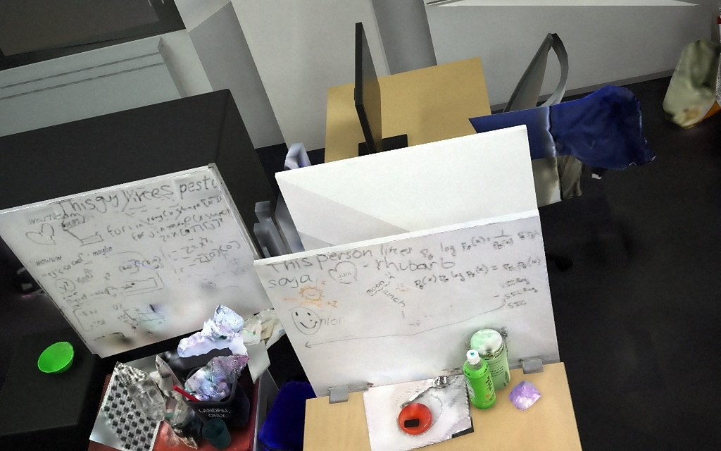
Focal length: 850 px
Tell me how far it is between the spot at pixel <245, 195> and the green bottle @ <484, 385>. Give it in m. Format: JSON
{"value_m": 1.47}
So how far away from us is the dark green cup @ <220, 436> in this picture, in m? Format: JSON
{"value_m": 2.56}
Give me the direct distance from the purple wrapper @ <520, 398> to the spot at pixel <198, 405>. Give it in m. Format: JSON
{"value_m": 0.97}
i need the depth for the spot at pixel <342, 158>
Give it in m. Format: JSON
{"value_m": 3.21}
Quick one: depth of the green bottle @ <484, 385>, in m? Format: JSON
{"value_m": 2.21}
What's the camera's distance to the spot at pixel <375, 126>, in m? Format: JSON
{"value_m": 2.88}
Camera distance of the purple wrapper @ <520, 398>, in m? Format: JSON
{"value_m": 2.28}
